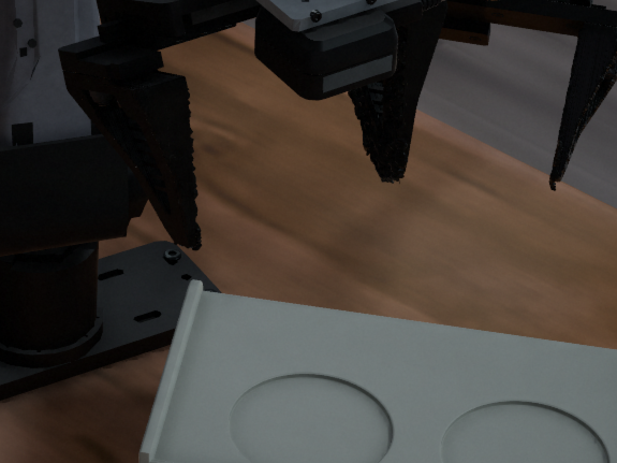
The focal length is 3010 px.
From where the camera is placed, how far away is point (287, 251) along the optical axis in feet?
5.39

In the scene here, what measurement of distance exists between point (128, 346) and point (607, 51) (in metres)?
0.29

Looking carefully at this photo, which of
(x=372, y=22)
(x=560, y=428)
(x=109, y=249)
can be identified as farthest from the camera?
(x=109, y=249)

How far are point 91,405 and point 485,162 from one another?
31.4cm

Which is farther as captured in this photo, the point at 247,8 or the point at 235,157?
the point at 235,157

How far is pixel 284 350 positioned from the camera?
1.46 meters

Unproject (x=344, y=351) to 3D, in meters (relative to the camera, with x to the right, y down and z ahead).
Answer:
(0.018, 0.058, 1.459)

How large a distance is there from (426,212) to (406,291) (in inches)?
2.93

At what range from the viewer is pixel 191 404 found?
4.660 ft

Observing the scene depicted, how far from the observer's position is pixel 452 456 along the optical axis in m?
1.41

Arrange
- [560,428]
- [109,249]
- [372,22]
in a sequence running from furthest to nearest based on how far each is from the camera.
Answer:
[109,249]
[560,428]
[372,22]

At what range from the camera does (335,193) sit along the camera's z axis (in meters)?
1.69

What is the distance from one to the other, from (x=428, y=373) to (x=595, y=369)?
0.269ft

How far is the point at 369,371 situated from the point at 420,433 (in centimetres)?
5.0

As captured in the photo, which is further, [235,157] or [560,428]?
[235,157]

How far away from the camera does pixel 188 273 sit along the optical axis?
5.258ft

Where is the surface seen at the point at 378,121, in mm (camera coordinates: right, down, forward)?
(28, -44, 1211)

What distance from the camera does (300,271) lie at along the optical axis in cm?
163.1

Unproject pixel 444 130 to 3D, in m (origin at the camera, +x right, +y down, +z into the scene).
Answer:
(0.079, -0.059, 1.747)

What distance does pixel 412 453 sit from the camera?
4.601ft

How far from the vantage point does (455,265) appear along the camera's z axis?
1.64m

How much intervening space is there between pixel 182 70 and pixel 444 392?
1.332 feet
